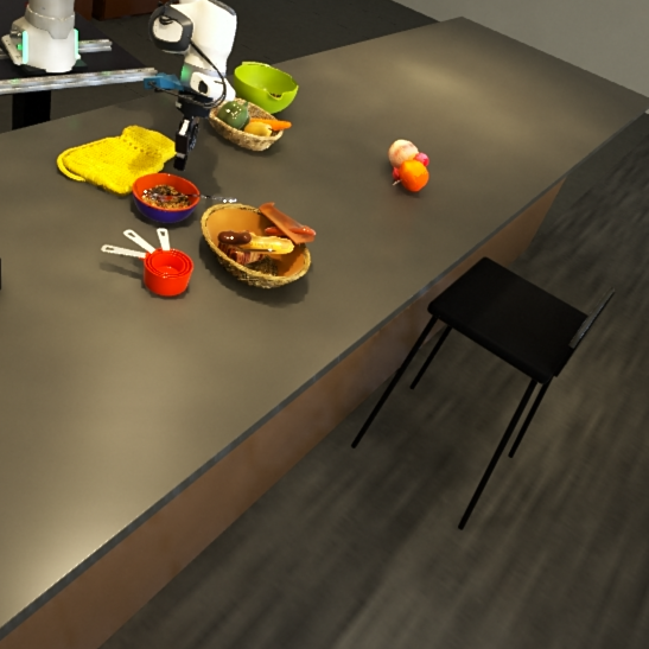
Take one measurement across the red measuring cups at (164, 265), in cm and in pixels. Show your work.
Real span ≈ 16.0 cm
Endpoints: (124, 232), (187, 284)
Span in pixels = √((187 − 124)² + (284 − 232)²) = 82 px
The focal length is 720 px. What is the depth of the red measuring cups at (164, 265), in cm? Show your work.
Depth = focal length × real span ÷ span in pixels = 720 × 16.0 ÷ 82 = 140.5 cm
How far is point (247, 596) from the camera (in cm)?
184.1
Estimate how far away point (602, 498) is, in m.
2.382
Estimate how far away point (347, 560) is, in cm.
198.7
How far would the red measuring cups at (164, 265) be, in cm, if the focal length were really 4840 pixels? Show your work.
Depth = focal length × real span ÷ span in pixels = 4840 × 16.0 ÷ 82 = 944.4 cm
